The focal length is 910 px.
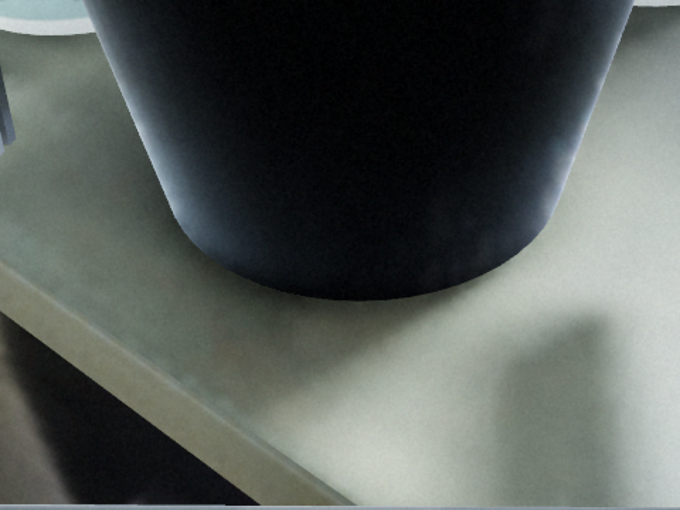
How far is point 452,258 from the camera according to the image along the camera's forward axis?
0.391 feet

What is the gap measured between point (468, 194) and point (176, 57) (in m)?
0.04

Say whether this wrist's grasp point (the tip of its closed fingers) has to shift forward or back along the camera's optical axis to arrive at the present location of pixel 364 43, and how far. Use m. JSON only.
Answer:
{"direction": "back", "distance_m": 0.031}

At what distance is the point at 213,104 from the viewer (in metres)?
0.10

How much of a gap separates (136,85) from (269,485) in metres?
0.05

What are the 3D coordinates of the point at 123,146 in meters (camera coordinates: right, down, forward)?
(-0.036, -0.018, 0.151)

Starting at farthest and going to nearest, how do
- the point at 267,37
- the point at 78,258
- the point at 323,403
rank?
the point at 78,258 > the point at 323,403 > the point at 267,37

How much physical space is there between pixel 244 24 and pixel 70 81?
0.09 m

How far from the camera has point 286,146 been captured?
101 mm

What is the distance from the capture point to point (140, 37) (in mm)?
98

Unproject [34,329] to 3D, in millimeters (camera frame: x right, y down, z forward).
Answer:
(-48, 12, 141)

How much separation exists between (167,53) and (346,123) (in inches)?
0.82

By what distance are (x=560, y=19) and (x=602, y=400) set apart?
46 mm

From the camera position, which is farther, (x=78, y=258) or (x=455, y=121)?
(x=78, y=258)

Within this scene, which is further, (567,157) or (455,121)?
(567,157)

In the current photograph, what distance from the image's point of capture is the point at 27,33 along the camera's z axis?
180mm

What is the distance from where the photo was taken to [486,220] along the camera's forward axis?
0.12 m

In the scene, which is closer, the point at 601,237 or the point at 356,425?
the point at 356,425

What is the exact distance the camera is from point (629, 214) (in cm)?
13.4

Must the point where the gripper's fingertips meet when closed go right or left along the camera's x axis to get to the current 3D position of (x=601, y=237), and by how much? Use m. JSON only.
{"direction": "right", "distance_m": 0.037}

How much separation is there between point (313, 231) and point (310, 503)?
33mm

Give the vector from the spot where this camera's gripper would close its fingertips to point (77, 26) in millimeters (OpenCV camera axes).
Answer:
(-52, -14, 58)

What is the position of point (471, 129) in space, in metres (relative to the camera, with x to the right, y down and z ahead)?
(0.015, -0.014, 0.101)

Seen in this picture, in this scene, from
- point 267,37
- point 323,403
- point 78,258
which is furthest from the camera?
point 78,258

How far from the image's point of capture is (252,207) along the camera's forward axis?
0.368 feet

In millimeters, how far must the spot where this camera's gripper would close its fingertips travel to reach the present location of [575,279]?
47

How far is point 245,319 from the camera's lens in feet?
0.40
